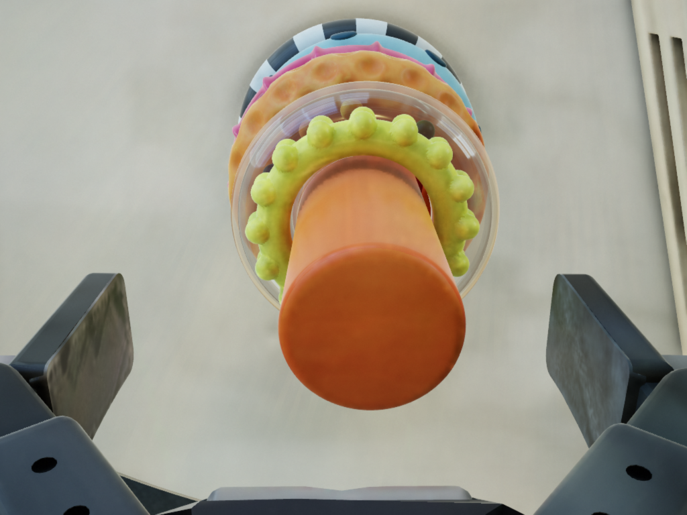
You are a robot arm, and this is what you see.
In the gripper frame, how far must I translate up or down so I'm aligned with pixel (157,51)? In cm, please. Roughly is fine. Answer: up by 4 cm
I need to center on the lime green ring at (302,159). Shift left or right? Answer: left
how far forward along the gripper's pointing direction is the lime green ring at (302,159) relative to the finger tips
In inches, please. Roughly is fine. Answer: 2 in
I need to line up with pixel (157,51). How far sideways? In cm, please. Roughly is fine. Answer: left by 8 cm
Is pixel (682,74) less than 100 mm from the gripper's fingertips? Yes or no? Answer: no
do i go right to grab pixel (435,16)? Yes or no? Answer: yes
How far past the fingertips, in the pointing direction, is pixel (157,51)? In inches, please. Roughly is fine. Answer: 7 in
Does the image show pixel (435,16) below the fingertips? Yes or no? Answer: no
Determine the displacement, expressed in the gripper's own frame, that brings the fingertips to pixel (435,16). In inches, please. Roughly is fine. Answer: right by 2 in, then up by 2 in, then forward by 7 in
